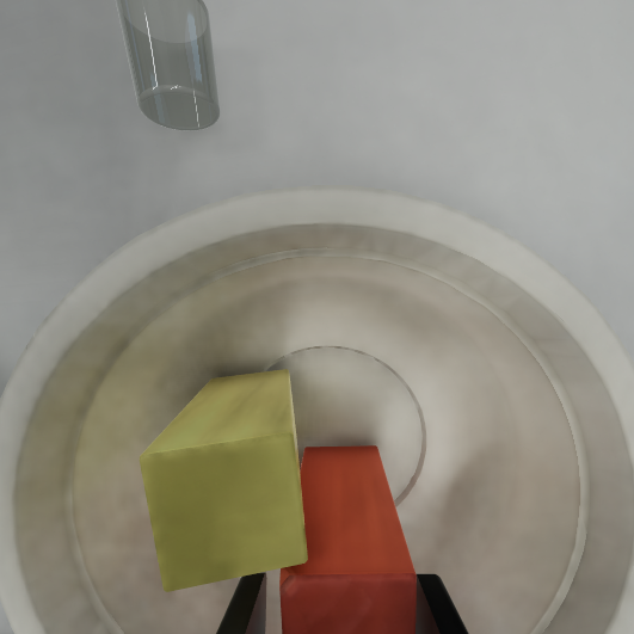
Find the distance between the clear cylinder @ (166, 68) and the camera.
The distance between the lens and the clear cylinder @ (166, 68) is 4.0 inches.
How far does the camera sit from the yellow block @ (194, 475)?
The image puts the yellow block @ (194, 475) at a depth of 2.4 inches.
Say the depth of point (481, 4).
By my estimate, point (481, 4) is 4.7 inches from the camera.
